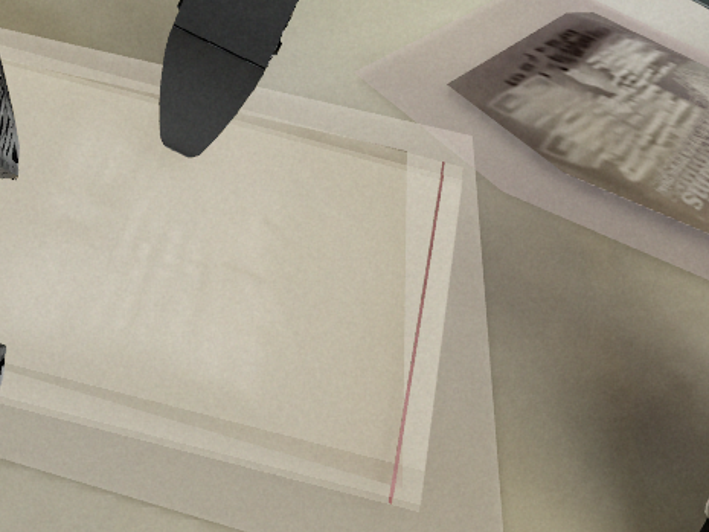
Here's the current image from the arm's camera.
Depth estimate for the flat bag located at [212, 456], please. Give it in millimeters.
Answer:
272 millimeters
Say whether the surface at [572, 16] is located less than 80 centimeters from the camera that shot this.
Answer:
Yes
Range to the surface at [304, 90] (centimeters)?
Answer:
43.7 centimeters
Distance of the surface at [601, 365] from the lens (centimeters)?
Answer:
34.4 centimeters
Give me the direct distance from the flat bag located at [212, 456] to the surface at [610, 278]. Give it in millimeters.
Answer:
162 millimeters
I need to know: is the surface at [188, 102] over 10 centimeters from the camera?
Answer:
Yes
